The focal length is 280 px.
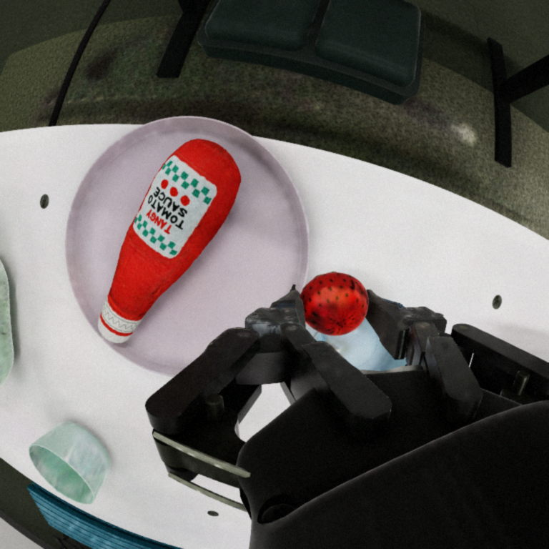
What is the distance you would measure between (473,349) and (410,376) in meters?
0.040

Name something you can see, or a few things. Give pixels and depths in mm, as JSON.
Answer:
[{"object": "red ketchup bottle", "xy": [193, 174], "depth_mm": 190}, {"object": "red round fruit", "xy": [346, 297], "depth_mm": 158}, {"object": "green cup", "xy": [90, 461], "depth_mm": 271}]

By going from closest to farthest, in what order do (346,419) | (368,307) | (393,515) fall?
(393,515) → (346,419) → (368,307)

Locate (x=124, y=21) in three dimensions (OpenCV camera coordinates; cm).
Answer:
(-63.4, -107.0, 70.9)

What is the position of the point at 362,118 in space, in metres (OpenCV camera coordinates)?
(0.288, -0.513, 0.787)

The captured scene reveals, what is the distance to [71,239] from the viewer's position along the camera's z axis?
25.9cm

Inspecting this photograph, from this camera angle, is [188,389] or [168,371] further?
[168,371]

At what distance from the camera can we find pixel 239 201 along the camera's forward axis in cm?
26.5

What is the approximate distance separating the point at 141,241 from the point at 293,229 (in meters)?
0.141

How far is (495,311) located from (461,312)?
0.211ft

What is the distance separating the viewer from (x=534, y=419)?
0.065 ft

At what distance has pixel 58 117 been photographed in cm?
77.5

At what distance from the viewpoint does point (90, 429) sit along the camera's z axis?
0.318 m

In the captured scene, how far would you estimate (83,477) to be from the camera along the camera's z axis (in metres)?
0.242

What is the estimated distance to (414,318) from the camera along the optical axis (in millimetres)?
127

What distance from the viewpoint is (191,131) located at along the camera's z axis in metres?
0.253

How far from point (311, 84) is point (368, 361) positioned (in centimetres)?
87.0

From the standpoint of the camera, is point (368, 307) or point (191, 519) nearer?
point (368, 307)
